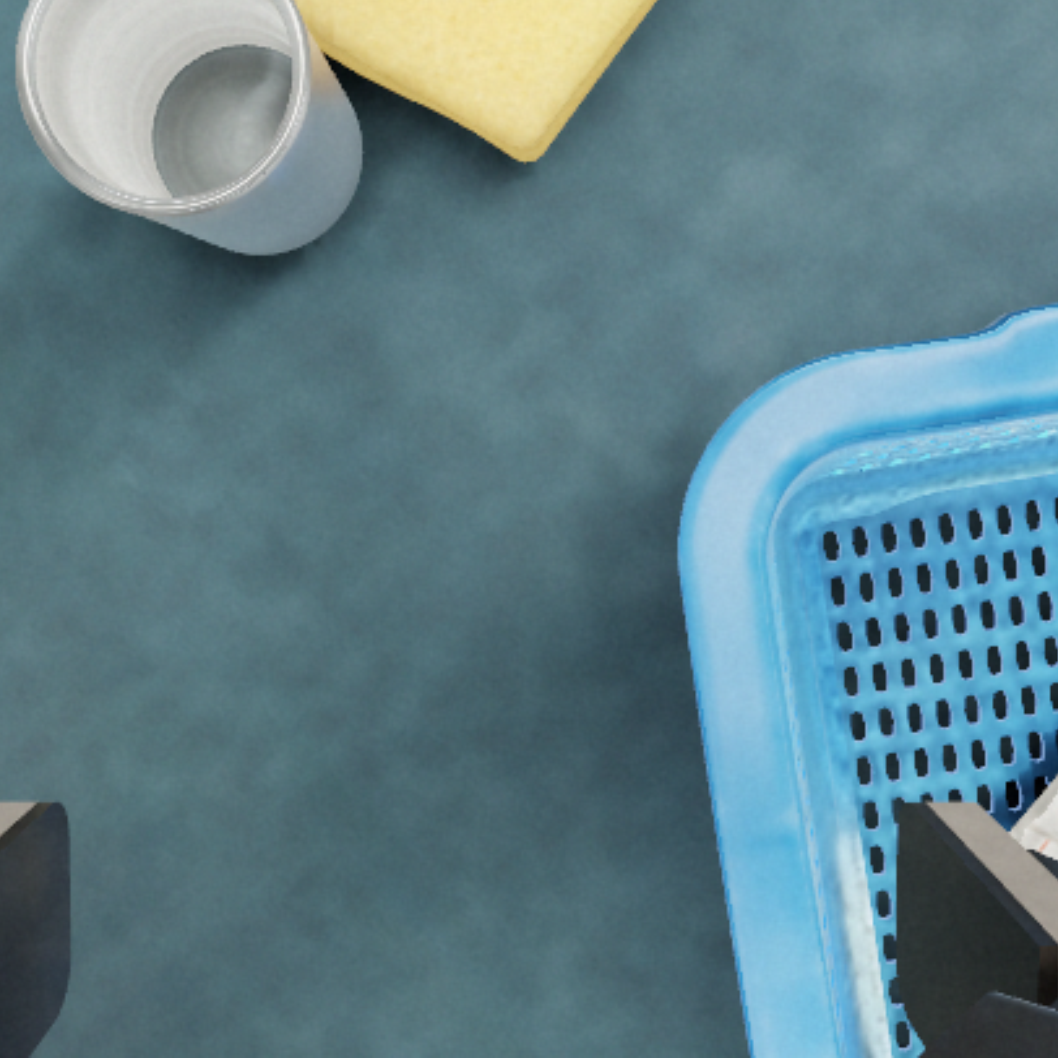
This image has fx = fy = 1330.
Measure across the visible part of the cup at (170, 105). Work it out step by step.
Physical size ≈ 5.3 cm
Edge pixels: (55, 168), (307, 31)
Size in the image = sqrt((307 - 55)^2 + (168 - 31)^2) = 287 px
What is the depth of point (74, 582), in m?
0.347
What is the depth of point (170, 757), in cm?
34.9
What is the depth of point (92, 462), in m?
0.345
